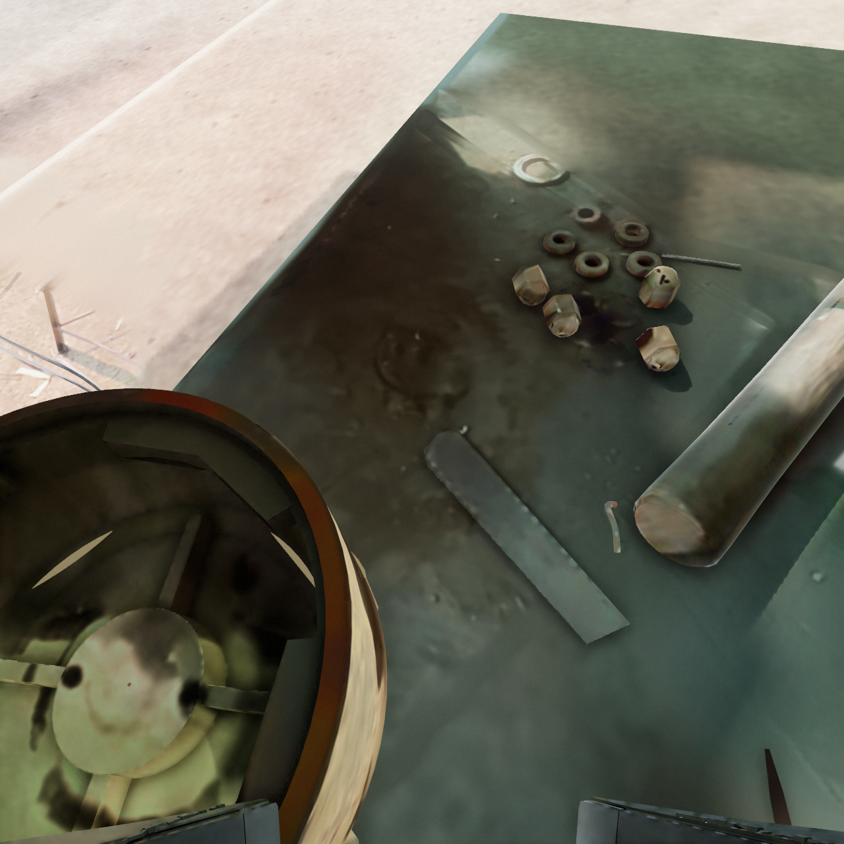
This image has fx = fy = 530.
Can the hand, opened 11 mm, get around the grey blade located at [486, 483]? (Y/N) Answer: N
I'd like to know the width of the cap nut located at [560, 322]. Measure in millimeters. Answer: 18
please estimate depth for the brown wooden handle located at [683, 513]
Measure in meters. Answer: 0.198
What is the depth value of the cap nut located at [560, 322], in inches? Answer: 11.2
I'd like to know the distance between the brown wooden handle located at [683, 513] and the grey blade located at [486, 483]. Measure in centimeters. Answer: 8.4
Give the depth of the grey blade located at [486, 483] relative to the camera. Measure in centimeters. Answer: 24.8
